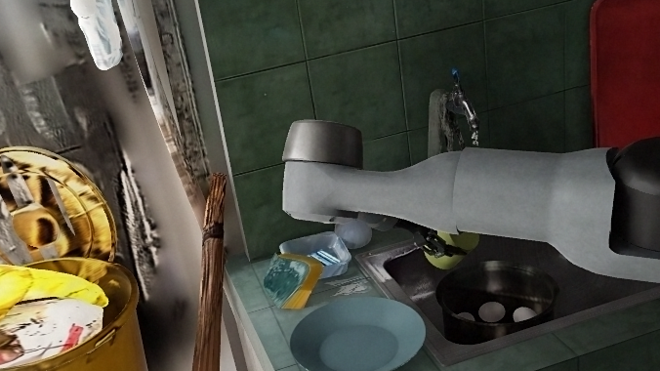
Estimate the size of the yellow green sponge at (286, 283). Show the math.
Actual span ≈ 11.7 cm
Opposite edges: (276, 306), (301, 255)
Span in pixels = √((301 − 276)² + (306 − 255)²) = 57 px
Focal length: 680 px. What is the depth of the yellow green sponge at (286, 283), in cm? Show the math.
Depth = focal length × actual span ÷ span in pixels = 680 × 11.7 ÷ 57 = 139.6 cm
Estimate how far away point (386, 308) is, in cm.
124.2
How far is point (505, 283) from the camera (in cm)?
140.9
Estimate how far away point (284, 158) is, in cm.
77.0
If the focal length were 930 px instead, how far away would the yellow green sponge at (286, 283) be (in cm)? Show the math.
Depth = focal length × actual span ÷ span in pixels = 930 × 11.7 ÷ 57 = 190.9 cm
